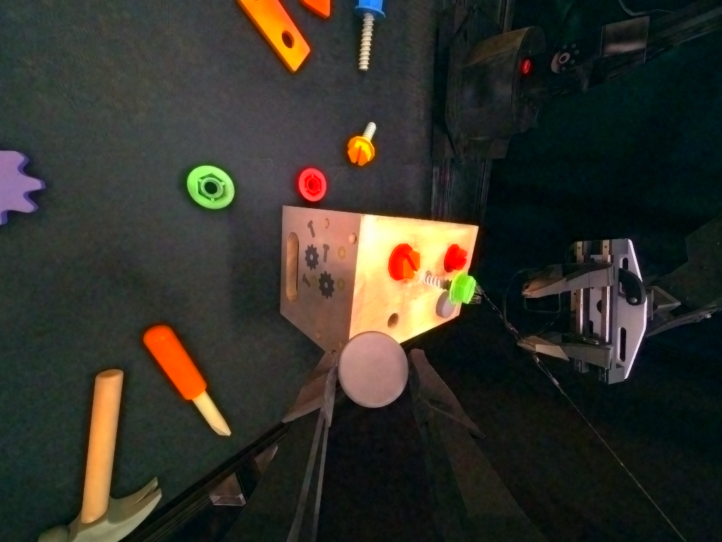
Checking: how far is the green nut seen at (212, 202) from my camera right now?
approximately 20.2 centimeters
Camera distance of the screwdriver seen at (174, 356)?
approximately 20.6 centimeters
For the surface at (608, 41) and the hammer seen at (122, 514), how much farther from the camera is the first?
approximately 4.2 centimeters
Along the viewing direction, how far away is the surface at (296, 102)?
approximately 23.9 centimeters
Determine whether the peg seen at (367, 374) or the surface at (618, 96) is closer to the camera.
the peg seen at (367, 374)
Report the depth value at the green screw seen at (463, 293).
approximately 21.1 centimeters
